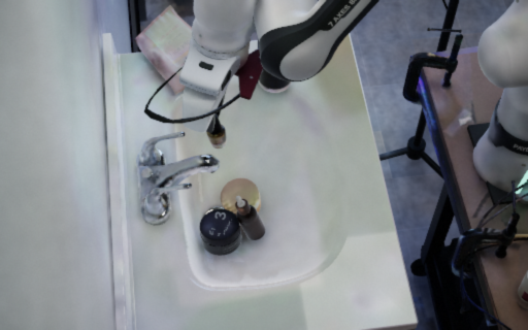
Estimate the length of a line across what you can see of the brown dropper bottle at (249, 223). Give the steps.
True size ≈ 3.7 cm
Endpoints: (242, 227), (260, 218)
Size in the image = √((260 - 242)² + (227 - 218)²) = 20 px
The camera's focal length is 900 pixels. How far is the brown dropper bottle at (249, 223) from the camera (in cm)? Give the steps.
Distance = focal length · true size / size in the image = 900 · 3.7 / 20 = 166.5 cm
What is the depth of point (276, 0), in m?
1.250
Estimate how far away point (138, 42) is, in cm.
170.6
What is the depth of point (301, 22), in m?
1.211
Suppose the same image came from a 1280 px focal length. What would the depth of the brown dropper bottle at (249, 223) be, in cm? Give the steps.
Distance = focal length · true size / size in the image = 1280 · 3.7 / 20 = 236.8 cm
